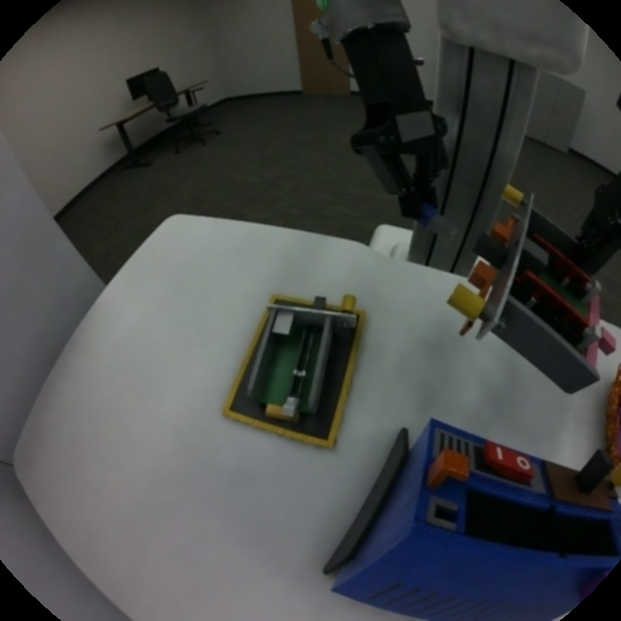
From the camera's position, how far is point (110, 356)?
30.9 cm

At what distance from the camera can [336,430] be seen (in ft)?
0.777

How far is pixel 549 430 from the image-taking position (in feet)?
0.663

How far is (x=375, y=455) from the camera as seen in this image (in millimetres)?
224

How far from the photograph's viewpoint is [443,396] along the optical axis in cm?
24.8

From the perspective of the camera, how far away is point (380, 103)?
0.152 metres

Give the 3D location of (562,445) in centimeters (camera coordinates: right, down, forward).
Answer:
(28.2, 15.2, 18.8)

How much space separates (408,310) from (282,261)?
17.9cm

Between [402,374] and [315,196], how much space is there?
170.4cm

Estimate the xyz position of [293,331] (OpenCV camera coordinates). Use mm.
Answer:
(-18, 22, 291)

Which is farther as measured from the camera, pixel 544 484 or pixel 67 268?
pixel 67 268

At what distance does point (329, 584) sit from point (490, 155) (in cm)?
70.1

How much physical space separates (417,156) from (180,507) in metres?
0.386

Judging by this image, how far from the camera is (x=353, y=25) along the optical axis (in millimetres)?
102

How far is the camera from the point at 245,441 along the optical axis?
0.792 feet

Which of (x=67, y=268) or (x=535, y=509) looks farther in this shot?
(x=67, y=268)

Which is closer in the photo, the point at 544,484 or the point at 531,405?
the point at 544,484
